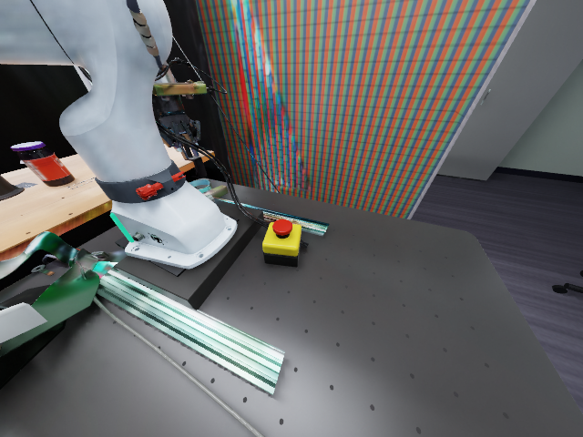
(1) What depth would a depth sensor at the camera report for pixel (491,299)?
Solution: Relative to the camera, pixel (491,299) sits at a depth of 314 mm.
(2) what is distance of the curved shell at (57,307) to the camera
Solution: The depth of the curved shell at (57,307) is 265 mm.
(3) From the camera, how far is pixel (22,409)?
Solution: From where the picture was taken, pixel (22,409) is about 211 mm away.
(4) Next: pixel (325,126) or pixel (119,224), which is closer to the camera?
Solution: For pixel (325,126) versus pixel (119,224), closer to the camera is pixel (119,224).
